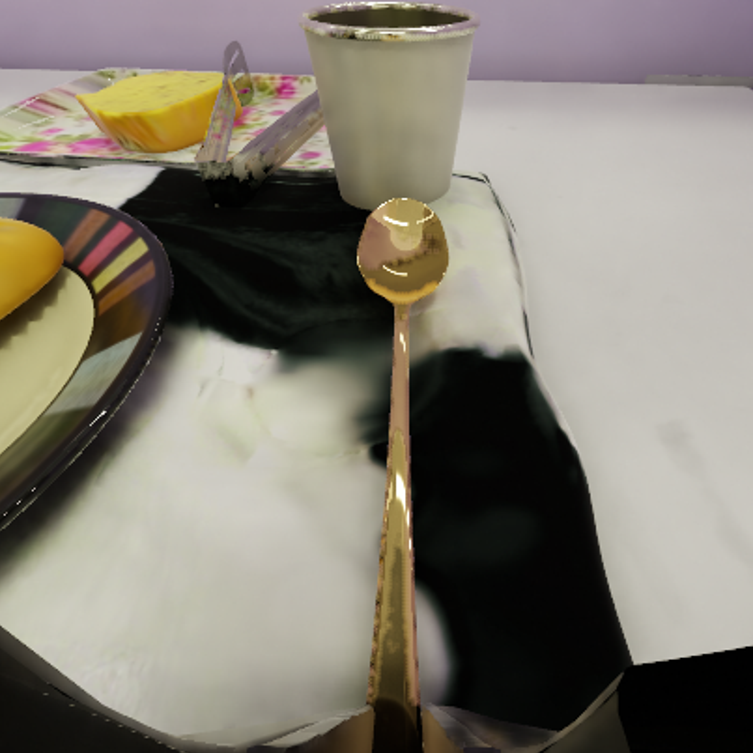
Which of the two, the cup near (406, 141) or the yellow bread slice near (148, 126), is closer to the fingers of the gripper? Answer in a sentence.
=> The hand is nearer to either the cup near (406, 141) or the yellow bread slice near (148, 126), and that one is the cup.
